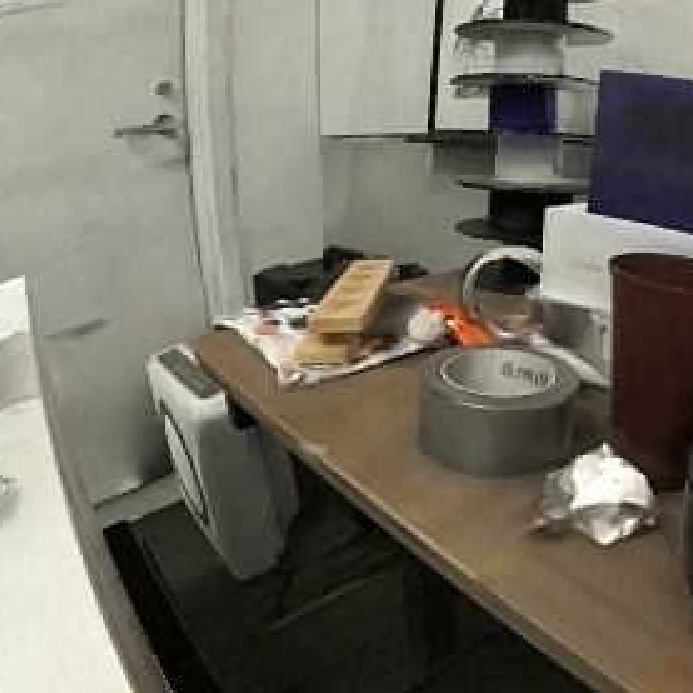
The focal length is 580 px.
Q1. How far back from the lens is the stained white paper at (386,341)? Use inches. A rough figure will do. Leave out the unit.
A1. 22

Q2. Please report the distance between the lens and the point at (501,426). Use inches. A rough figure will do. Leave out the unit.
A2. 13

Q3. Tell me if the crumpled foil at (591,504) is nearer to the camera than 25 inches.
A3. Yep

